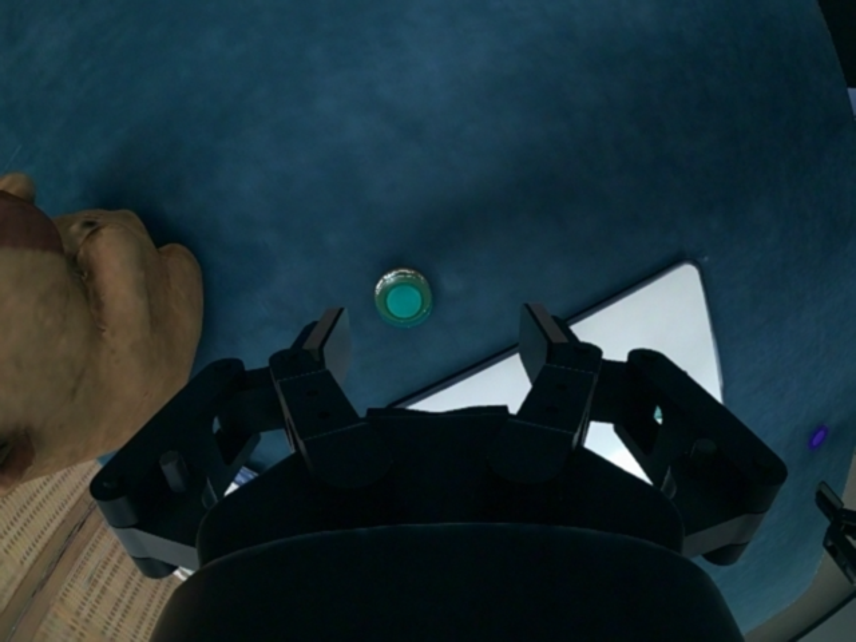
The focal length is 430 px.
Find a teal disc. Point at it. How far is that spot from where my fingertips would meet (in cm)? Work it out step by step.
Where the fingertips would meet: pixel (434, 330), depth ≈ 15.7 cm
Teal disc: pixel (396, 301), depth ≈ 22.5 cm
Forward = object depth - fingertip depth = 22.5 - 15.7 = 6.8 cm
Right of the fingertips ≈ -1.9 cm
Down from the fingertips ≈ -1.4 cm
Distance = sqrt(forward^2 + right^2 + down^2) = sqrt(6.8^2 + (-1.9)^2 + (-1.4)^2) = 7.2 cm
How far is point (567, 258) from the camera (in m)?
0.231
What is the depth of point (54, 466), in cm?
12.0
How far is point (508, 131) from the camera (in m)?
0.204
